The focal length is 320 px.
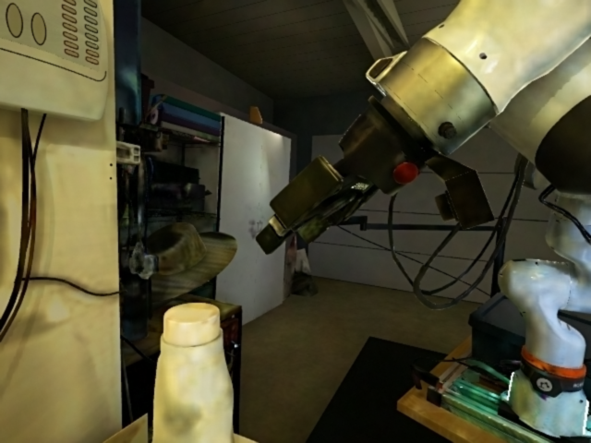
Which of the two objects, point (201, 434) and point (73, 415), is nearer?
point (201, 434)

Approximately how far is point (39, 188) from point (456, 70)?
1.566 ft

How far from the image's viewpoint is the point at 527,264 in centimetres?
76.0

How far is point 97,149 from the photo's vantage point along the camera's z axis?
46.8cm

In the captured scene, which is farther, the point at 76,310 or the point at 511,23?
the point at 76,310

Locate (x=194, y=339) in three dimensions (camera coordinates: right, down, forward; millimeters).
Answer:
(-107, 124, 341)

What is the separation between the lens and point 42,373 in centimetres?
42.3

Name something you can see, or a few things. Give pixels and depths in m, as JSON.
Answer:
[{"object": "white bottle", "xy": [183, 380], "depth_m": 0.335}]

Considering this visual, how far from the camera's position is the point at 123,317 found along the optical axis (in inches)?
34.60

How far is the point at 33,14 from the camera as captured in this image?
352 mm

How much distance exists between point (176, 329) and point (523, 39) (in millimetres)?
381

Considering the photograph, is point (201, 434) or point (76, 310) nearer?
point (201, 434)

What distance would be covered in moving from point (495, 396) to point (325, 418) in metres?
1.289

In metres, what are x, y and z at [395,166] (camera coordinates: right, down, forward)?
(0.082, -0.045, 0.265)

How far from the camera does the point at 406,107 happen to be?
0.241m

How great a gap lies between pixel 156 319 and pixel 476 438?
0.932 m

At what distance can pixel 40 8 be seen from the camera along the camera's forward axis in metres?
0.356

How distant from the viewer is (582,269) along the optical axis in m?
0.677
